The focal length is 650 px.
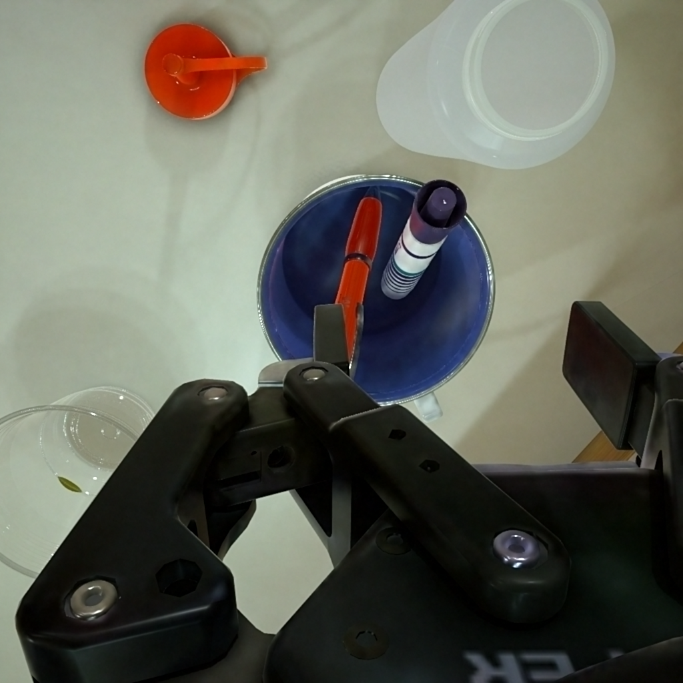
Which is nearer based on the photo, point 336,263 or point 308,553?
point 336,263

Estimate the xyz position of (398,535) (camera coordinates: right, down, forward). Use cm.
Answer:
(0.8, 2.6, 8.7)

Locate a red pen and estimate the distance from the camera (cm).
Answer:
(365, 235), 30.3 cm

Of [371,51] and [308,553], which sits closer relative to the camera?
[371,51]

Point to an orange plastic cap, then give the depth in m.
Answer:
(188, 81), 0.294 m

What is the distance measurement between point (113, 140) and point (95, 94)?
0.022 metres

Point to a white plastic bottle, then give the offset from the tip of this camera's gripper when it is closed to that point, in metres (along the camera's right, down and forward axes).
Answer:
(475, 108), offset (0.006, -0.059, -0.002)

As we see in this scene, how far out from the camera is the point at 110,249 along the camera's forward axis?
339mm

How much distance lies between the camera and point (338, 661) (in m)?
0.069

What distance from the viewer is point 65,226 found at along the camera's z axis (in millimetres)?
335

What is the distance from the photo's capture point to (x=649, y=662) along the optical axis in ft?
0.139

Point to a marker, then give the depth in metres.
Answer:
[411, 261], 0.274 metres

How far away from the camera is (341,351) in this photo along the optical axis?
13.7 cm

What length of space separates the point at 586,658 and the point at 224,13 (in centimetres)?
31.5

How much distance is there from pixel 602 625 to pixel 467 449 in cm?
31.7

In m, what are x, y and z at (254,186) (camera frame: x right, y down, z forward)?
(-0.045, -0.080, 0.333)

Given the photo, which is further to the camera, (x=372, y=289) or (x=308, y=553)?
(x=308, y=553)

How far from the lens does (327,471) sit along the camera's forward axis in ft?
0.412

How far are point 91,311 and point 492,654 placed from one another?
32.2 centimetres

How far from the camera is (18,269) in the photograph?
34.1 centimetres

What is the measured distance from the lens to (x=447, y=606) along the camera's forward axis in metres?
0.076
